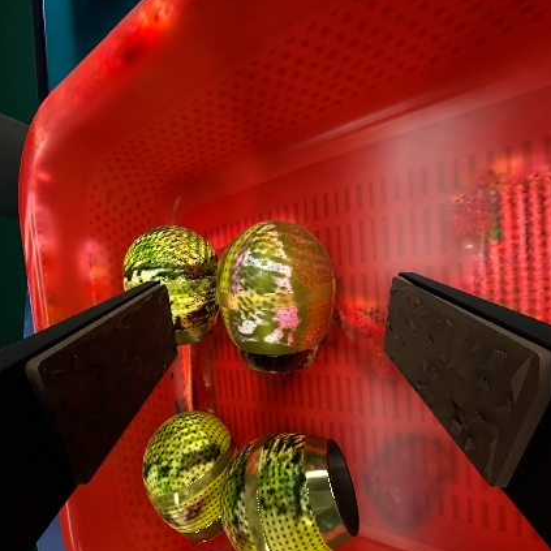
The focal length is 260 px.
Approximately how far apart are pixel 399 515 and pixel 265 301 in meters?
0.132

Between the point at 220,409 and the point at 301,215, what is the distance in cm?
13.8

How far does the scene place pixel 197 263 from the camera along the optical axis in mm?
131

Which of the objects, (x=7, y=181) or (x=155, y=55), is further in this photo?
(x=7, y=181)

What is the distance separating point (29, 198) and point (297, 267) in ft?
0.448

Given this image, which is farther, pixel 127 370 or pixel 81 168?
pixel 81 168

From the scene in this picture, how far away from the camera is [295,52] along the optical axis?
0.101 meters

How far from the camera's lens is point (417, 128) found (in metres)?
0.126

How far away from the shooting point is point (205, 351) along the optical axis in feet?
0.569

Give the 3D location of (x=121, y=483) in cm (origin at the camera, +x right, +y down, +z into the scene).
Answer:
(-9.4, 12.8, 13.3)

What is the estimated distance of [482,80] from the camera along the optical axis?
116mm

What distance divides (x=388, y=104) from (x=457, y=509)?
186mm

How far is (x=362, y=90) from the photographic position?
121mm

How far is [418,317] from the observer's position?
0.061 metres

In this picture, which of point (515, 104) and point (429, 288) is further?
point (515, 104)

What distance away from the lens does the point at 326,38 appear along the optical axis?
9.8cm

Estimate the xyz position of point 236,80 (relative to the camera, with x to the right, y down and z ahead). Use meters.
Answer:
(-0.016, -0.070, 0.108)
